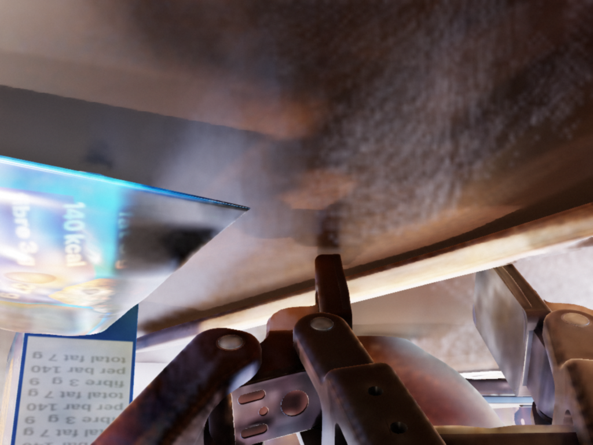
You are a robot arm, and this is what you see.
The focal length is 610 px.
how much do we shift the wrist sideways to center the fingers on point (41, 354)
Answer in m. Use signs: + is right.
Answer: -0.116
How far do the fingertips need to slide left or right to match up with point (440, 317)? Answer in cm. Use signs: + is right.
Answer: 3.4
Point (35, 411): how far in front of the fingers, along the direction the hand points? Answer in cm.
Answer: 1.0
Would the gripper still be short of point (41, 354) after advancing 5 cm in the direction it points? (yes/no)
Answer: no
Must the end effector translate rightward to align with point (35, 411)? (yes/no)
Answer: no
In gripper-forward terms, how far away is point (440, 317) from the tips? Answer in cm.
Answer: 8.4
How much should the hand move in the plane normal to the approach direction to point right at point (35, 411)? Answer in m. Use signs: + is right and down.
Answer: [-0.116, 0.051]
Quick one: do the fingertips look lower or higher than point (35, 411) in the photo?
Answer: higher
